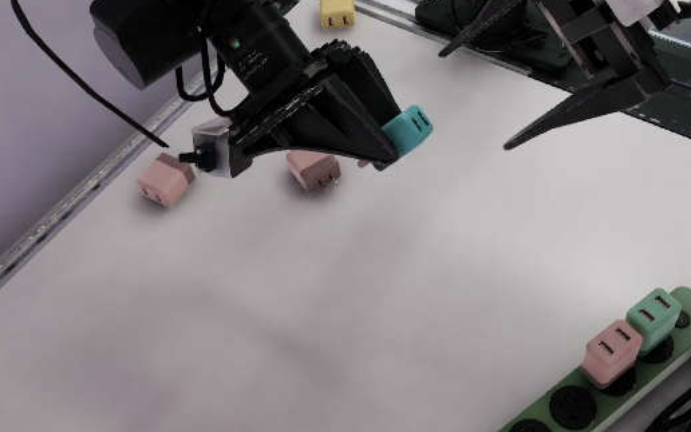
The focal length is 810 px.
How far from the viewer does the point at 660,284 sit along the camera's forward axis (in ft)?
2.386

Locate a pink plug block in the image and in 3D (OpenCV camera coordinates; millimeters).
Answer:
(624, 340), at (217, 97, 618)

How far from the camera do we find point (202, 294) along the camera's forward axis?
30.80 inches

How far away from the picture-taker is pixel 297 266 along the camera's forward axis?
2.584 feet

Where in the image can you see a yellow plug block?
(339,4)

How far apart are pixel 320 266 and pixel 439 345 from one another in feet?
0.468

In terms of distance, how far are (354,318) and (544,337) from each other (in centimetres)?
17.3

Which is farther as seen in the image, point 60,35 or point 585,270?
point 60,35

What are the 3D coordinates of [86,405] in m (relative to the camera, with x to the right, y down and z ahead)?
(-0.227, 0.167, 0.730)

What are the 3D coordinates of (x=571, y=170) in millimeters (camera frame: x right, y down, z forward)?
(232, -47, 816)

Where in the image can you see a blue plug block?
(415, 127)

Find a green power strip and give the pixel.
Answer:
[576, 399]

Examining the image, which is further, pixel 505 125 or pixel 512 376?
pixel 505 125

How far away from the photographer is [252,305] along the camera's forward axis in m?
0.768

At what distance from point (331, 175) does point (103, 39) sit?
297 mm

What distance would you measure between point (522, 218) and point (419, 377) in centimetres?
19.6

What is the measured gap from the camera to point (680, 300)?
68.3 cm

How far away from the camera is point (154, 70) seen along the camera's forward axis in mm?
590

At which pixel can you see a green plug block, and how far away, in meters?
(654,317), 0.624 meters

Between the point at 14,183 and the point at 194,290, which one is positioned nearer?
the point at 194,290

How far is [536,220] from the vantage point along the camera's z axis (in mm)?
785

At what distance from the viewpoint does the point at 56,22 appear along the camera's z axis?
2.711ft
